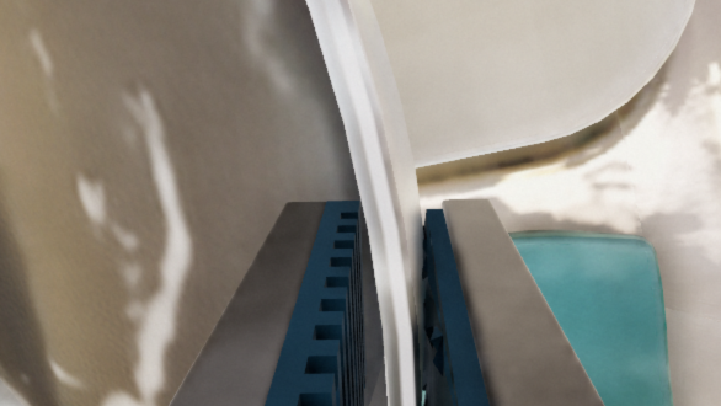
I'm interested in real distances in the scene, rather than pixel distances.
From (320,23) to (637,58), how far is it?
155mm

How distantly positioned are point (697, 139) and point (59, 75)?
0.210 meters

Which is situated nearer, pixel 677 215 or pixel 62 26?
pixel 62 26

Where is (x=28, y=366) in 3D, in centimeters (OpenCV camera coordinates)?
(-8.8, 4.4, 16.3)

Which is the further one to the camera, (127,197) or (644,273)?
(644,273)

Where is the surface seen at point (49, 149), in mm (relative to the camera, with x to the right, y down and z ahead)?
(-63, -11, 124)

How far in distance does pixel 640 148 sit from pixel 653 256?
0.151ft

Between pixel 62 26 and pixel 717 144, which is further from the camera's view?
pixel 717 144

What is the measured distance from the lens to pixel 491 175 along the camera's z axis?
25.3 cm

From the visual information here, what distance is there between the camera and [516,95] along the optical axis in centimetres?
18.6

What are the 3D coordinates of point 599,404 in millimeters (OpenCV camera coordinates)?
(15, 12, 35)

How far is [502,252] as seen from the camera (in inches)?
2.20

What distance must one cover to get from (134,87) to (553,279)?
0.554 ft

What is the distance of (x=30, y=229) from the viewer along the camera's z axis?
0.139 metres

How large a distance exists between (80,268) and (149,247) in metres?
0.027

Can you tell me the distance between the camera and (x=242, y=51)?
0.088m

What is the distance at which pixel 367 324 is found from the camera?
93 mm

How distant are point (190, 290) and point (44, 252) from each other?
4.7 centimetres

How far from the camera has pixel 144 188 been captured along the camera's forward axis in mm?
111

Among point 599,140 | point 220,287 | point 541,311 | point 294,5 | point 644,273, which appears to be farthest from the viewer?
point 599,140

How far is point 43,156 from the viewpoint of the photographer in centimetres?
12.6

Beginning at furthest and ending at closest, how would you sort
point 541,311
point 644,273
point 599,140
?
point 599,140
point 644,273
point 541,311

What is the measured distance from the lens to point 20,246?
144 millimetres
